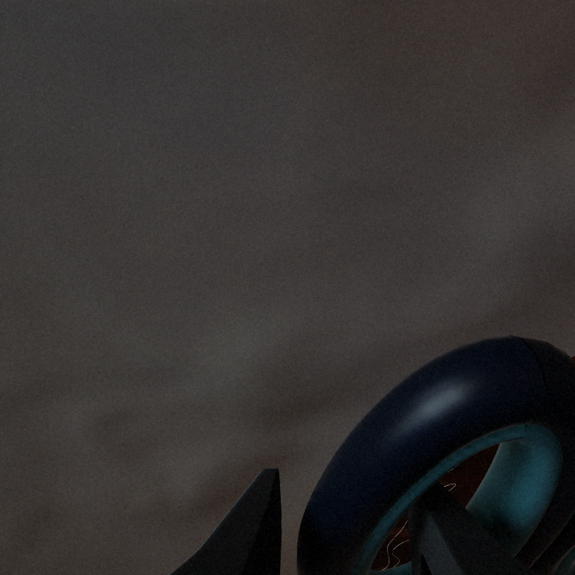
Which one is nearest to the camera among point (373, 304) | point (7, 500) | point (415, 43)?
point (415, 43)

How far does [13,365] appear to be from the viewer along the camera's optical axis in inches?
14.71

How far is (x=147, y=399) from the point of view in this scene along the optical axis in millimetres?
407

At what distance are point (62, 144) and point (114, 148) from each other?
0.078ft

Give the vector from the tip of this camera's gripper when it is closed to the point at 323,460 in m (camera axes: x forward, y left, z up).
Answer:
(0.365, -0.018, -0.096)

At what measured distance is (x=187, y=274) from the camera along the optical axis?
1.139 ft

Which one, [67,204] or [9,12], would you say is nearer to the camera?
[9,12]

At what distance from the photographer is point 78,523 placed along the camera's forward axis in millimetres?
491

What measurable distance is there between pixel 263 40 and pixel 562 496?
231 millimetres

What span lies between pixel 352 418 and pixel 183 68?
0.280 metres

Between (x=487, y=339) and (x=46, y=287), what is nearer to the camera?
(x=487, y=339)

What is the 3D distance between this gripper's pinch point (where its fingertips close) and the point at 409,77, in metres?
0.228

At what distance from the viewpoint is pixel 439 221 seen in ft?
1.136

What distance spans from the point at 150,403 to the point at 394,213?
204mm

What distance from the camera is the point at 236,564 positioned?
7.6 cm

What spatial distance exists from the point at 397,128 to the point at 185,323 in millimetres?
167

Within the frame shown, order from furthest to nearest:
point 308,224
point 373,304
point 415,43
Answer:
point 373,304 → point 308,224 → point 415,43

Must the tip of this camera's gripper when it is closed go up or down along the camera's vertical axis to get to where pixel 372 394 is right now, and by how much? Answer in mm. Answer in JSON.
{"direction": "down", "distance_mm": 37}

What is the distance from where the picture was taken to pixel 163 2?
0.834 feet

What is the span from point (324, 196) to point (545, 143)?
119 millimetres

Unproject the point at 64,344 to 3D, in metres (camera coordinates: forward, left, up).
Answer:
(0.369, 0.135, -0.034)

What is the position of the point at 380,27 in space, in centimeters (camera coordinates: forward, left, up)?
(27.2, -4.1, 11.5)

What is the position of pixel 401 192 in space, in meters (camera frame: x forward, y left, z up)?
(0.331, -0.062, 0.052)

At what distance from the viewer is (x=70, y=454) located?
0.433 meters

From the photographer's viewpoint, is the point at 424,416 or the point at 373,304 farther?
the point at 373,304

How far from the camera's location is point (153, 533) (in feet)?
1.671

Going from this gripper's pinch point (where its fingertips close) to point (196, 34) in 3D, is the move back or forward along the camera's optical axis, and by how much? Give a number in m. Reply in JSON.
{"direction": "forward", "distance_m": 0.149}
